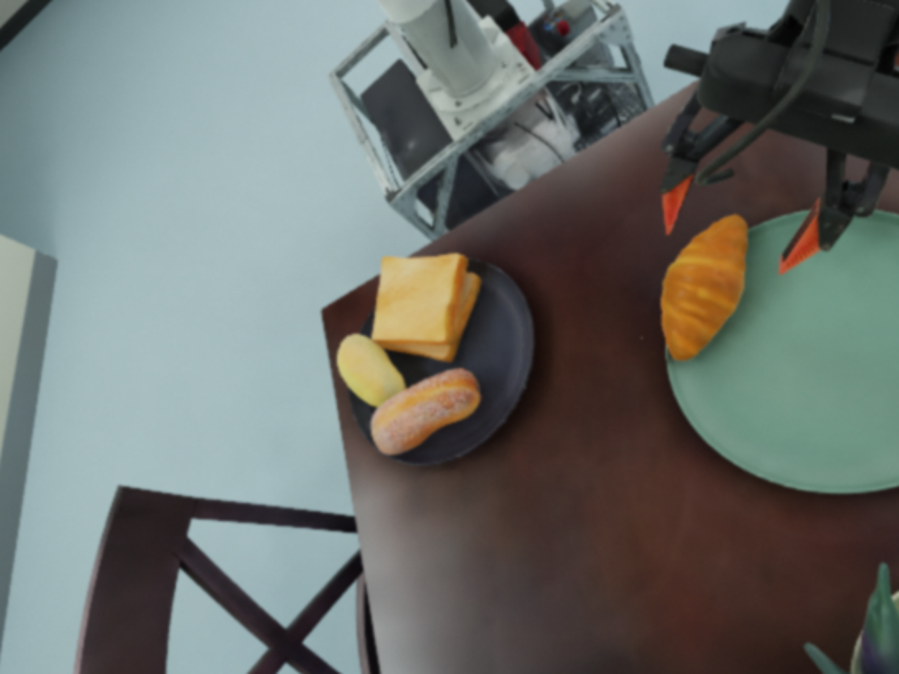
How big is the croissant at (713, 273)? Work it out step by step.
True span ≈ 12.5 cm
Edges: (664, 335), (747, 231)
Span in pixels = sqrt((747 - 664)^2 + (335 - 231)^2) = 133 px
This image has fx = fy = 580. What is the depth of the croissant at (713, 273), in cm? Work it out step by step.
Depth = focal length * true span / span in pixels = 580 * 12.5 / 133 = 54.5 cm
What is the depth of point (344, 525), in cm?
92.8
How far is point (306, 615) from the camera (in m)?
0.850
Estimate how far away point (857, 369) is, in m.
0.504
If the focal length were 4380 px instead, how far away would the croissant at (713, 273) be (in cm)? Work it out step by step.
Depth = focal length * true span / span in pixels = 4380 * 12.5 / 133 = 411.7 cm
